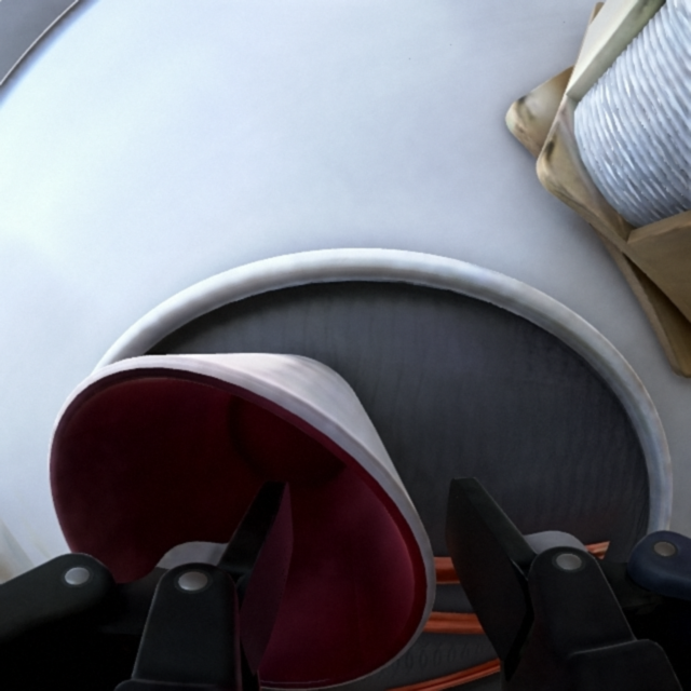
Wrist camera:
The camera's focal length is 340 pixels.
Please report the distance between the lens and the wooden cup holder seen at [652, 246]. The depth is 11.3 cm.
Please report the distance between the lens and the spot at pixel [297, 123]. The depth is 17.3 cm.
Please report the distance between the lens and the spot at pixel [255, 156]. The depth is 17.6 cm.
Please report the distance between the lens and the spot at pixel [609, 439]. The depth is 14.4 cm.
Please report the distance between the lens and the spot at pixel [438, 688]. The depth is 16.1 cm.
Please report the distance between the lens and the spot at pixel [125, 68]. The depth is 18.1 cm.
